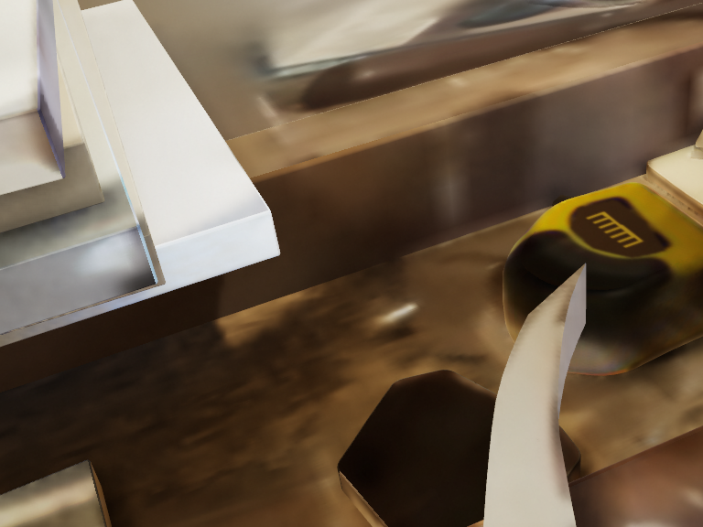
Which is at less depth: point (x=50, y=177) or point (x=183, y=120)?

point (x=50, y=177)

Give me the depth of point (x=568, y=188). Roughly is fine. Say it as you would aloud.

forty-three centimetres

What's the distance from my viewpoint to point (x=551, y=502)? Roughly is fine. Say it as you would aloud.

eighteen centimetres

Compare the depth of point (x=95, y=262) and point (x=297, y=177); which is closer to the camera?

point (x=95, y=262)

